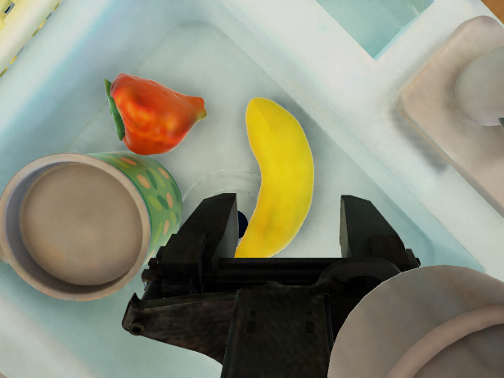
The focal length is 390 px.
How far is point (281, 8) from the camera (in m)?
0.154
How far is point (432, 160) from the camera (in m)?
0.164
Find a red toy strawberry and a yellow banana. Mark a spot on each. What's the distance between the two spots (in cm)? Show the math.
Red toy strawberry: pixel (159, 131), depth ~ 18.0 cm
Yellow banana: pixel (269, 224), depth ~ 19.7 cm
Difference in the image plane ~ 6.7 cm
Depth difference = 19.7 - 18.0 = 1.7 cm
Straight-line distance = sqrt(difference in the image plane**2 + depth difference**2) = sqrt(6.7**2 + 1.7**2) = 6.9 cm
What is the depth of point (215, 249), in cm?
13.9
